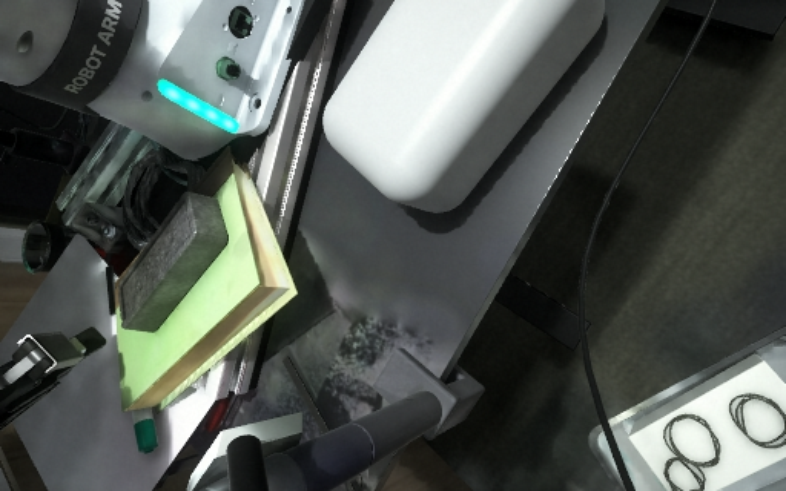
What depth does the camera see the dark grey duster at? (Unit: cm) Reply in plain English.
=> In this image, the depth of the dark grey duster is roughly 40 cm.
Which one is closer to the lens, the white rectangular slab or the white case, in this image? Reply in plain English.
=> In the comparison between the white rectangular slab and the white case, the closer to the camera is the white case.
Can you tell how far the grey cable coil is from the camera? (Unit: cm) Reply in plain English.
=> The camera sees the grey cable coil at a depth of 55 cm.
